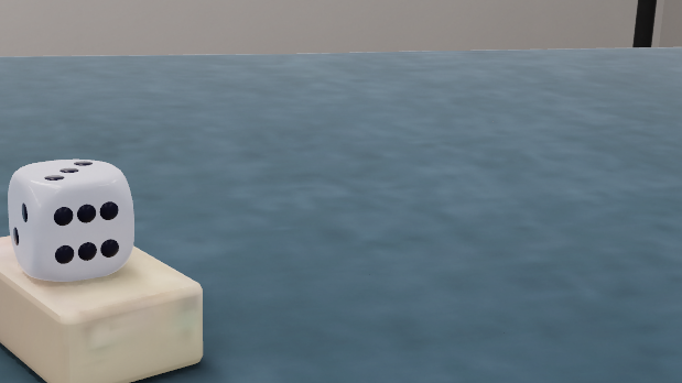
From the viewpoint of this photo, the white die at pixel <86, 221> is 7.1 inches away.
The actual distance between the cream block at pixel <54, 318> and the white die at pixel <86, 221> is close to 0.7 inches.
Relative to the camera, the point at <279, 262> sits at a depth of 9.4 inches.
